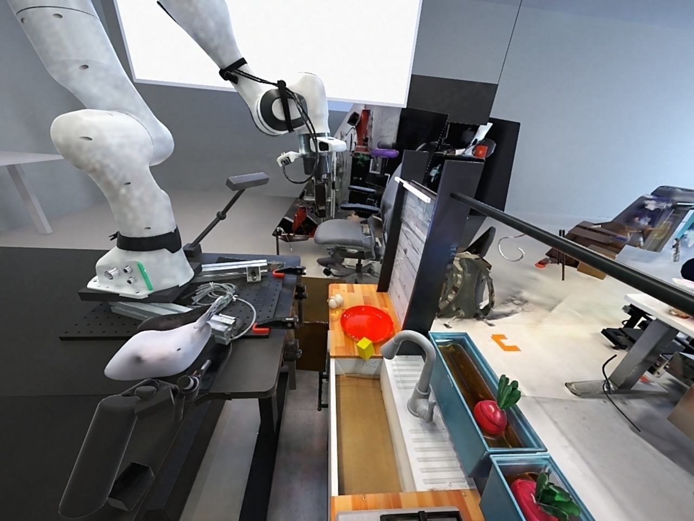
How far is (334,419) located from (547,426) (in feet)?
4.02

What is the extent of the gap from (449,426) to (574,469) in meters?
1.03

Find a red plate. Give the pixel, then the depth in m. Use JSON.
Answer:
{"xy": [378, 324], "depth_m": 0.882}

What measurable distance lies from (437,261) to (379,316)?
372mm

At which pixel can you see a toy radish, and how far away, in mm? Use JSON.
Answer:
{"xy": [494, 415], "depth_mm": 449}

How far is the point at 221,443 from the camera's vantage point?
1.03m

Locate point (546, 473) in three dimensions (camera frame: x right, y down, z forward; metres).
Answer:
(0.252, 0.268, 0.320)

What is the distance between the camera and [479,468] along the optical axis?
1.435ft

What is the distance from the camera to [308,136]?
64.6 cm

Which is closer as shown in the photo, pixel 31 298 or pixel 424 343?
pixel 424 343

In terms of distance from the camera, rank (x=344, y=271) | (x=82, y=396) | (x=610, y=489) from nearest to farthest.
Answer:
(x=82, y=396)
(x=610, y=489)
(x=344, y=271)

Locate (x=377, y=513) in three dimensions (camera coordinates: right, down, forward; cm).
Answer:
(5.2, 43.1, 43.4)

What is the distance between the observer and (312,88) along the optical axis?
23.85 inches

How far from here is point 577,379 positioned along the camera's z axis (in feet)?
4.82

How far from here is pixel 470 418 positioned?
437 millimetres

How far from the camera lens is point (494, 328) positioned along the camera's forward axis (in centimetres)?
183.0

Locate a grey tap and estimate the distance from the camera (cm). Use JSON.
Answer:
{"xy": [385, 350], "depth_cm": 59.1}

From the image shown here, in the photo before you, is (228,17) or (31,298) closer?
(228,17)

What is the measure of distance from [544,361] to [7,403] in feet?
7.11

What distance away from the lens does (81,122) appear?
0.42 m
